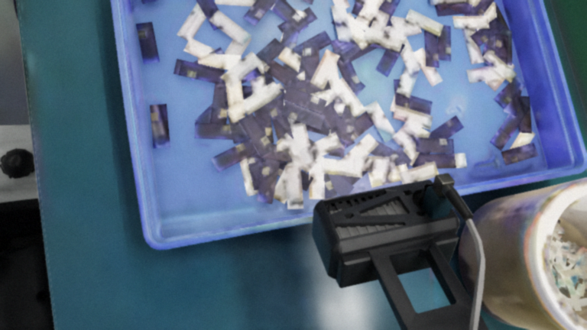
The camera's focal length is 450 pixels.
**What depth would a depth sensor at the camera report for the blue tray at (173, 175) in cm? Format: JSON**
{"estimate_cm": 32.7}

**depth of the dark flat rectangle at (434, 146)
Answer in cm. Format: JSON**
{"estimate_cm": 36.4}

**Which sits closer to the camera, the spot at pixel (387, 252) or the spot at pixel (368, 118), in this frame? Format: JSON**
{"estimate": "spot at pixel (387, 252)"}

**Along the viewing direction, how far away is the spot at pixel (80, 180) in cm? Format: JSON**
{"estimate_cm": 32.5}

